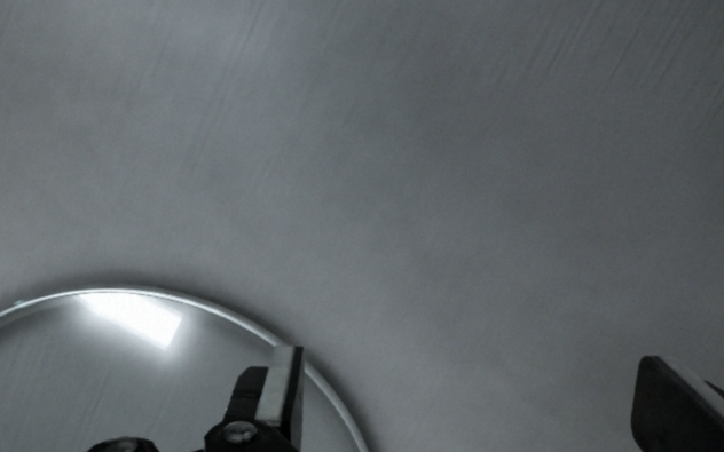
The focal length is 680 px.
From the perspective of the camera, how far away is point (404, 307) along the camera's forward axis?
12.50 inches

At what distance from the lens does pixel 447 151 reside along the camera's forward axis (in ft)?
0.982

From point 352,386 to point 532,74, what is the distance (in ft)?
0.542

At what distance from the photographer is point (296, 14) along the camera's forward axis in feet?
0.938

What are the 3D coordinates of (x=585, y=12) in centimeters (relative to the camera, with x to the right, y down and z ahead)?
(9.2, -8.8, 28.4)

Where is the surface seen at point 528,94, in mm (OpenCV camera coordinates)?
(71, -56, 293)

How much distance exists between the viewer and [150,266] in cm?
31.5

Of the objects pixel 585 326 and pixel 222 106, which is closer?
pixel 222 106

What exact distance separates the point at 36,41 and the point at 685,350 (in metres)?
0.324

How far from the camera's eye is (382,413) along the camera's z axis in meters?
0.331

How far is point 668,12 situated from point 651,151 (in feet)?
0.189

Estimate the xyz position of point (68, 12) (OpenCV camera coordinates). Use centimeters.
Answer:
(-12.6, -9.2, 28.7)

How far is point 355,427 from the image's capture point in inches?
12.59

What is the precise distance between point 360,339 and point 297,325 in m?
0.030

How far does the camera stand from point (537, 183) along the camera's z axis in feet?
0.991

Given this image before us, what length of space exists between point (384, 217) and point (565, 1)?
11.8 centimetres

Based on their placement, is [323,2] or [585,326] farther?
[585,326]

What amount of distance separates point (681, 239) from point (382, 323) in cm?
13.8

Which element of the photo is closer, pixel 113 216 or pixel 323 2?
pixel 323 2

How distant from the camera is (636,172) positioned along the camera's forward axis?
0.300m

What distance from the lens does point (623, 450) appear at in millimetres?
333
